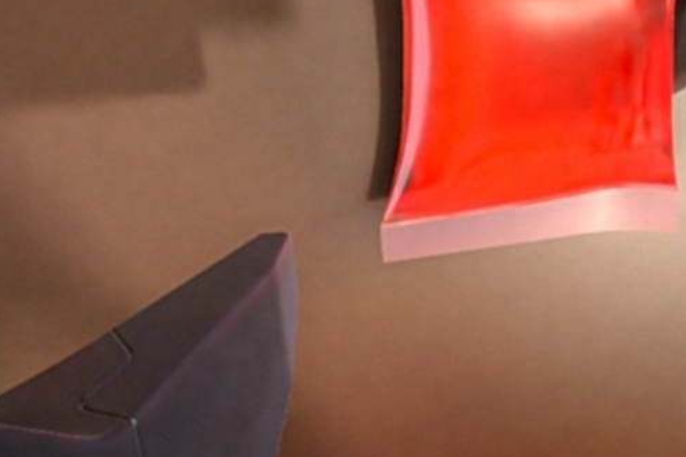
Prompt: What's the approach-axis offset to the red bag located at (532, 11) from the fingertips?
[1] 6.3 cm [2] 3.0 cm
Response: 2

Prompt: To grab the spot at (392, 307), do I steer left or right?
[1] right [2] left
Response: 2

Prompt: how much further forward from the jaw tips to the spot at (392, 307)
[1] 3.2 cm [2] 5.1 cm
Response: 2

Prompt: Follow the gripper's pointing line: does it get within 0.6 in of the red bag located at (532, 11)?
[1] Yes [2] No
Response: 2

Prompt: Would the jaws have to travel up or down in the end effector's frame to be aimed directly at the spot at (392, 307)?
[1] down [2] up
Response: 1

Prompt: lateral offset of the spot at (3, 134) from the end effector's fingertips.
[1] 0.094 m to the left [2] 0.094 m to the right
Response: 1

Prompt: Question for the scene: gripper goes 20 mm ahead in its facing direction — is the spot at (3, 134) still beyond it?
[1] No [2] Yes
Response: 2

